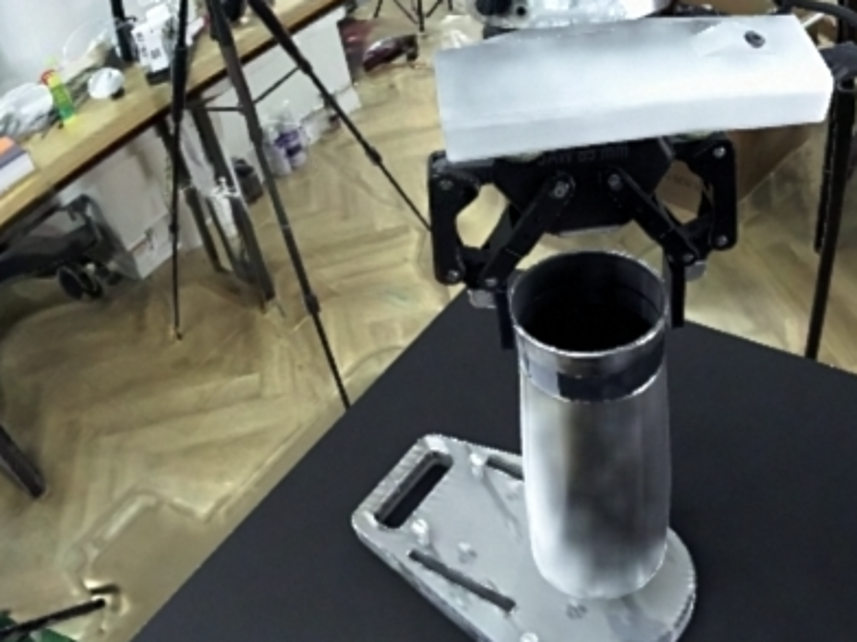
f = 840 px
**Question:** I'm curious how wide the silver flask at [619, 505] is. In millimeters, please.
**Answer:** 83

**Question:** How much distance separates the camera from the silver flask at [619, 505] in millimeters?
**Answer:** 472

